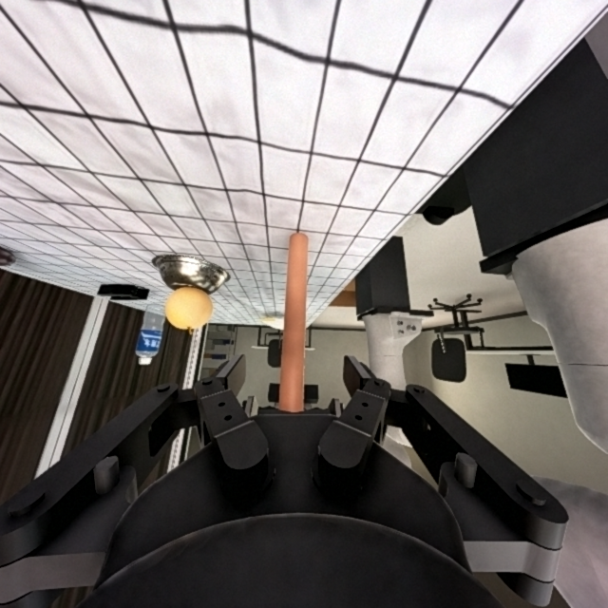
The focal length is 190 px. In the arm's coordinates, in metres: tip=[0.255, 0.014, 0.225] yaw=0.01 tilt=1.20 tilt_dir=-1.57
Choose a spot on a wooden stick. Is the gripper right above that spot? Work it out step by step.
Wooden stick: at (293, 370)
Spot straight below the gripper: (301, 198)
Gap right in the image ≈ -0.002 m
Gap up in the image ≈ -0.054 m
Image right, in the arm's axes = (cos(yaw), sin(yaw)) = (cos(0.01), sin(0.01)) = (1.000, 0.010)
Image up, in the arm's axes = (-sin(yaw), cos(yaw)) = (-0.010, 1.000)
Move = gap right × image right + gap up × image up = -0.002 × (1.000, 0.010) + (-0.054) × (-0.010, 1.000) = (-0.001, -0.054) m
New position = tip + move = (0.255, 0.014) + (-0.001, -0.054) = (0.254, -0.040) m
Distance to move = √((-0.001)² + (-0.054)²) = 0.054 m
Lined up (within 0.02 m)? 0.054 ≥ 0.02, so no
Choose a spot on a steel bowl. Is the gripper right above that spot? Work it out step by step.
Steel bowl: at (185, 266)
Spot straight below the gripper: (301, 198)
Gap right in the image ≈ -0.191 m
Gap up in the image ≈ -0.145 m
Image right, in the arm's axes = (cos(yaw), sin(yaw)) = (cos(0.01), sin(0.01)) = (1.000, 0.010)
Image up, in the arm's axes = (-sin(yaw), cos(yaw)) = (-0.010, 1.000)
Move = gap right × image right + gap up × image up = -0.191 × (1.000, 0.010) + (-0.145) × (-0.010, 1.000) = (-0.190, -0.147) m
New position = tip + move = (0.255, 0.014) + (-0.190, -0.147) = (0.065, -0.133) m
Distance to move = √((-0.190)² + (-0.147)²) = 0.240 m
Lined up (within 0.02 m)? 0.240 ≥ 0.02, so no
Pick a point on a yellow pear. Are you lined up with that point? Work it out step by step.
Yellow pear: at (191, 305)
Spot straight below the gripper: (301, 198)
Gap right in the image ≈ -0.177 m
Gap up in the image ≈ -0.158 m
Image right, in the arm's axes = (cos(yaw), sin(yaw)) = (cos(0.01), sin(0.01)) = (1.000, 0.010)
Image up, in the arm's axes = (-sin(yaw), cos(yaw)) = (-0.010, 1.000)
Move = gap right × image right + gap up × image up = -0.177 × (1.000, 0.010) + (-0.158) × (-0.010, 1.000) = (-0.175, -0.160) m
New position = tip + move = (0.255, 0.014) + (-0.175, -0.160) = (0.080, -0.146) m
Distance to move = √((-0.175)² + (-0.160)²) = 0.237 m
Lined up (within 0.02 m)? 0.237 ≥ 0.02, so no
